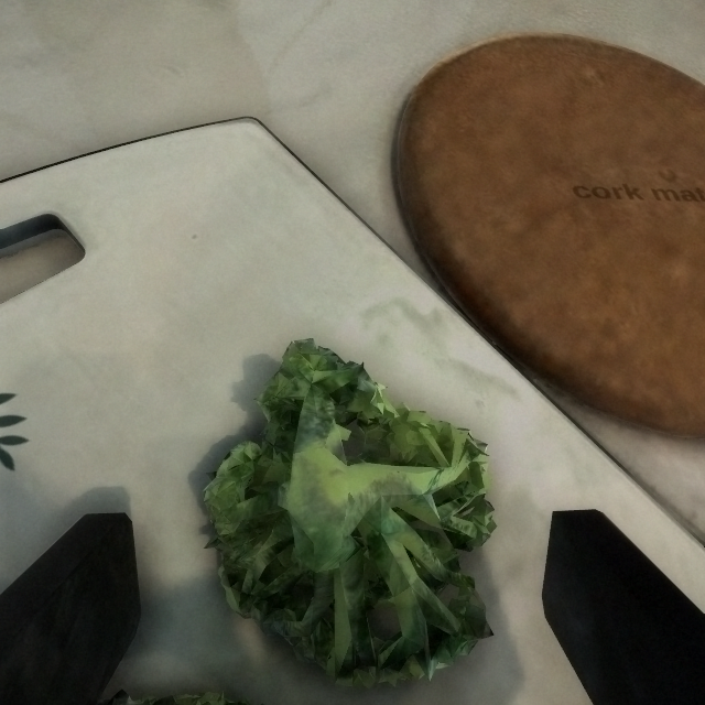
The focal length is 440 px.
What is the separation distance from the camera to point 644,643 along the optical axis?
50 mm

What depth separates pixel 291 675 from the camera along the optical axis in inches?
3.35

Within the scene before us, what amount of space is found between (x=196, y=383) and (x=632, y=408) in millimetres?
119

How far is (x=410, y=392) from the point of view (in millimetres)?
114

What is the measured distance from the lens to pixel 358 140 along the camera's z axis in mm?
162

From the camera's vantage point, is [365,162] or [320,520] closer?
[320,520]

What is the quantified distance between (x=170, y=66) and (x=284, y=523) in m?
0.17

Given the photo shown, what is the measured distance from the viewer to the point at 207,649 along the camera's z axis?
0.277ft

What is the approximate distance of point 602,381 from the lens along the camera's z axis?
128 mm

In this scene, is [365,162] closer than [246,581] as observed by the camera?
No

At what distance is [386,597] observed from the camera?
0.08 meters

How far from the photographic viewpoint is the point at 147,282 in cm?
11.3

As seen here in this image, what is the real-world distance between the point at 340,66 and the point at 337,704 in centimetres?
20.4

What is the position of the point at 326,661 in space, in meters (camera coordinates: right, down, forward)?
(-0.005, 0.055, 0.079)

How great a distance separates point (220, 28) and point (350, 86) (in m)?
0.06

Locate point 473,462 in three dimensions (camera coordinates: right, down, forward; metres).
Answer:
(0.025, 0.023, 0.091)

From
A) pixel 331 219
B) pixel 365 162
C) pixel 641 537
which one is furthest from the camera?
pixel 365 162
